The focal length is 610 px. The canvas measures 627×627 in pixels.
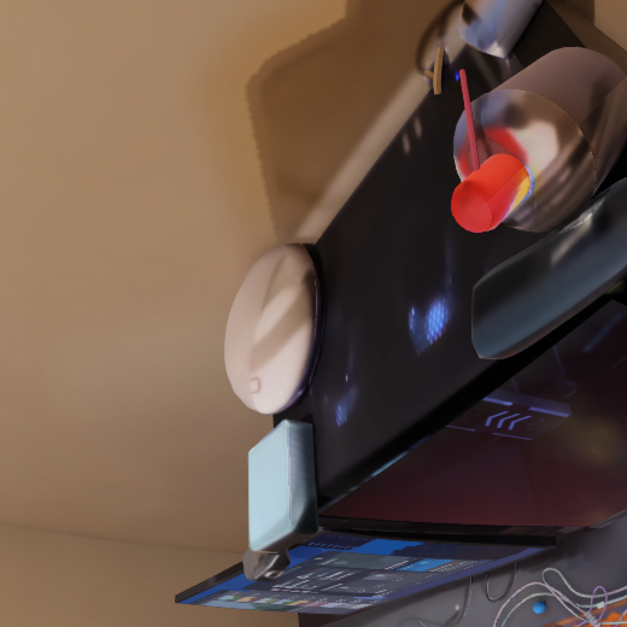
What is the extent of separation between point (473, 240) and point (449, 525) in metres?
0.313

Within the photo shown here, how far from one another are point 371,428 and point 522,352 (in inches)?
5.13

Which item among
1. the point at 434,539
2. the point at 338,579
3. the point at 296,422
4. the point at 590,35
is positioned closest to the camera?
the point at 590,35

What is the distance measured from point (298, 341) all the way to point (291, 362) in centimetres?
1.7

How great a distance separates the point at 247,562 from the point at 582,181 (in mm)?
485

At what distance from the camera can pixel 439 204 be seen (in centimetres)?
38.0

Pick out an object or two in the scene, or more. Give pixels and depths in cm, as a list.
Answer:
- glasses case [597,265]: 22.8 cm
- brownish-grey cylinder [556,144]: 20.8 cm

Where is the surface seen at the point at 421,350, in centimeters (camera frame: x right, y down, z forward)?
(6.5, 2.2, 36.2)

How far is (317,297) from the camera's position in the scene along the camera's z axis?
495 millimetres

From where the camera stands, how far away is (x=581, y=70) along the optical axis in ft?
0.768

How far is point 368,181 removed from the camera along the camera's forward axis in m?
0.482

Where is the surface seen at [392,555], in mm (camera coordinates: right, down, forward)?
(87, 268, 631)

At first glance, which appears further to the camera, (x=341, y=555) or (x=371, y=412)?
(x=341, y=555)

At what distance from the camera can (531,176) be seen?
0.722ft

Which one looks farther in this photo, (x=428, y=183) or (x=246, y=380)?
(x=246, y=380)

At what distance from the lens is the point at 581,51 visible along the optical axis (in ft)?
0.823

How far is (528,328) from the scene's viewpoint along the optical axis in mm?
259

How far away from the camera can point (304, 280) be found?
1.640ft
